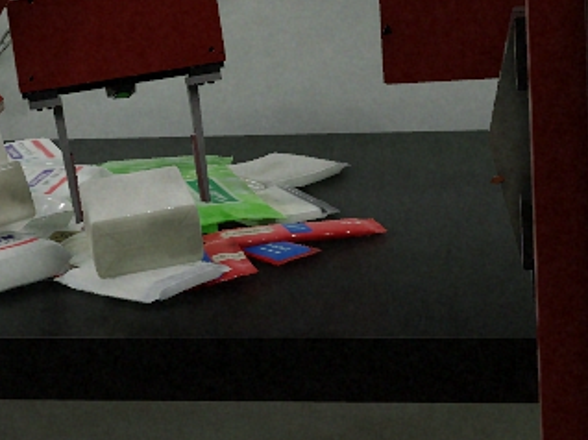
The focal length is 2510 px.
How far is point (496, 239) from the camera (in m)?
2.017
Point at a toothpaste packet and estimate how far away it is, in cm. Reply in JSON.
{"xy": [226, 254], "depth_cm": 199.7}
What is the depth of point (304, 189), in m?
2.212
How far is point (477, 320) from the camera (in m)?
1.827
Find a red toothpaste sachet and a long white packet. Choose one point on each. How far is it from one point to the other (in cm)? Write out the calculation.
Red toothpaste sachet: pixel (248, 233), depth ≈ 204.6 cm
Long white packet: pixel (163, 280), depth ≈ 193.4 cm
Difference in the image plane ≈ 8.3 cm
Depth difference = 204.6 - 193.4 = 11.2 cm
Total distance = √(difference in the image plane² + depth difference²) = √(8.3² + 11.2²) = 13.9 cm
